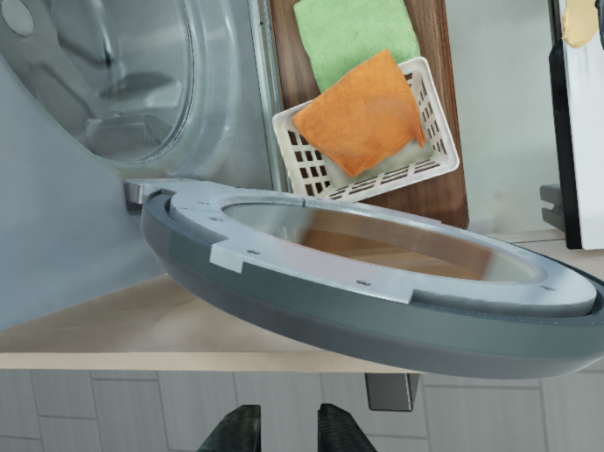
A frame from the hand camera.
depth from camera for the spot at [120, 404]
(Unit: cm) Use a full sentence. Seen from the camera, the spot at [120, 404] lies at a depth of 172.6 cm.
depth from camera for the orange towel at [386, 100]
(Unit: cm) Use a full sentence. Measured from the camera, the orange towel at [386, 100] is 40.4 cm away.
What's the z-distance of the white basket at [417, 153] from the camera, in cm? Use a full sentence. The distance from the camera to the white basket at [417, 153] is 45.8 cm.
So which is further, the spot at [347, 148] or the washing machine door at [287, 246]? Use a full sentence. Between the spot at [347, 148] and the washing machine door at [287, 246], the more distant from the lens is the spot at [347, 148].
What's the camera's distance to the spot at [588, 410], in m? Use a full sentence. In this image, the depth of the spot at [588, 410] is roughly 1.230 m.
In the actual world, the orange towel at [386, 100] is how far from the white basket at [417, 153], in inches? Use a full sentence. The actual distance between the orange towel at [386, 100] and the white basket at [417, 153] is close to 3.0 in.
